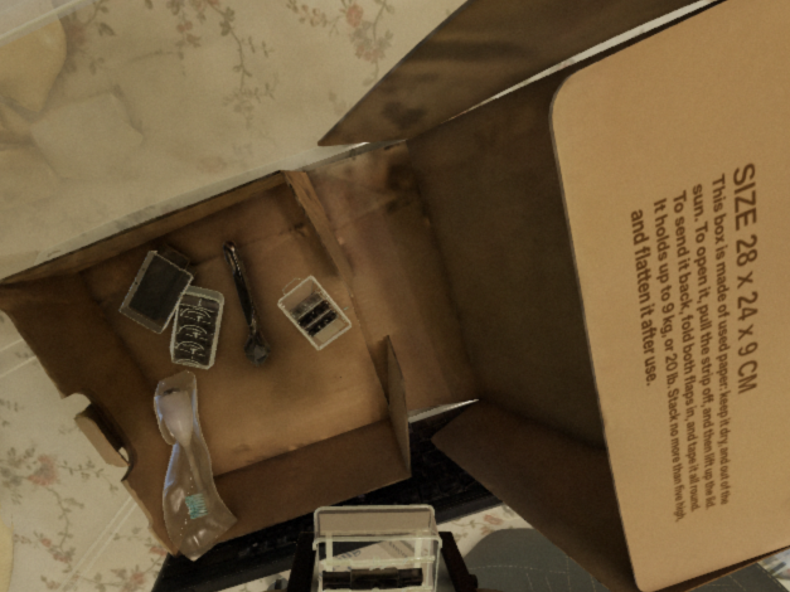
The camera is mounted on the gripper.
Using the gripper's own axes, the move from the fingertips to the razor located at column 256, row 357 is 10.6 cm left, 3.5 cm up and 24.8 cm forward.
